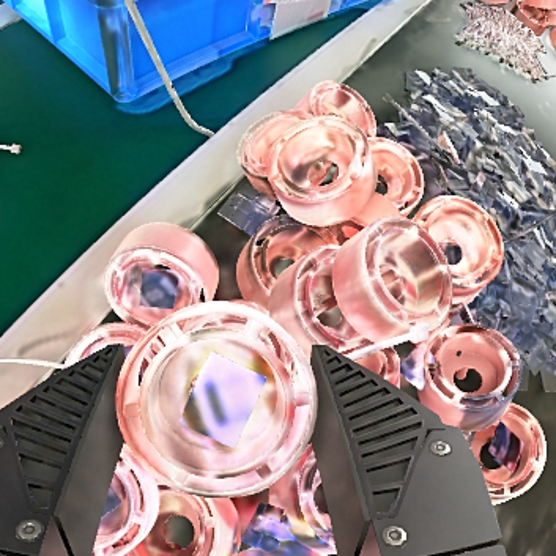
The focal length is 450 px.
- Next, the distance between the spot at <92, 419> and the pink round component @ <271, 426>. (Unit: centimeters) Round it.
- 5 cm
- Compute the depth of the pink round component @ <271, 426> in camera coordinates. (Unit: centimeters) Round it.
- 13 cm
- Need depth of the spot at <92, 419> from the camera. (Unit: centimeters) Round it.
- 10 cm
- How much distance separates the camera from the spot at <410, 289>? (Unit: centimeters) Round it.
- 21 cm
